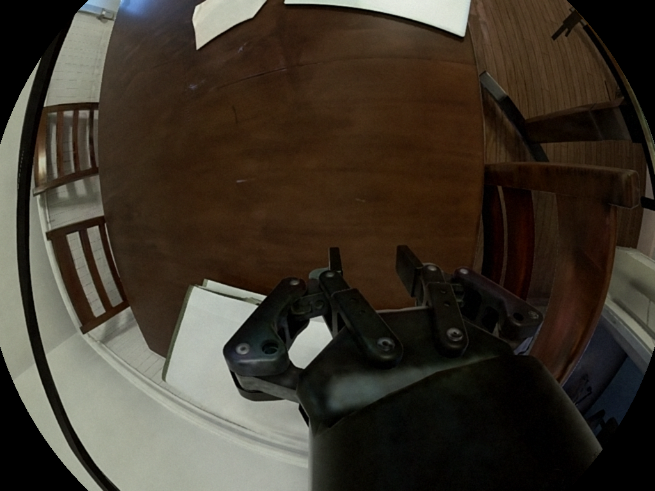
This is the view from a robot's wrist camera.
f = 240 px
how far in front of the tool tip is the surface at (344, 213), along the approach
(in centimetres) In the pointing direction, the distance still to close between the jaws and the surface at (344, 213) is 19.1 cm.
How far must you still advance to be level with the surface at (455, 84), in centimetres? The axial distance from the jaws to the surface at (455, 84) is 16.1 cm.
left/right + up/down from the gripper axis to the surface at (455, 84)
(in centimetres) The alignment correction needed for the surface at (455, 84) in the gripper frame is 16.1 cm right and 19.5 cm up.
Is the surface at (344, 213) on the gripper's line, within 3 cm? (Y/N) Y.
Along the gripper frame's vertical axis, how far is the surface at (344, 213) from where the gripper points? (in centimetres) The gripper's vertical error to the surface at (344, 213), expressed in its own frame, is 1.5 cm down.
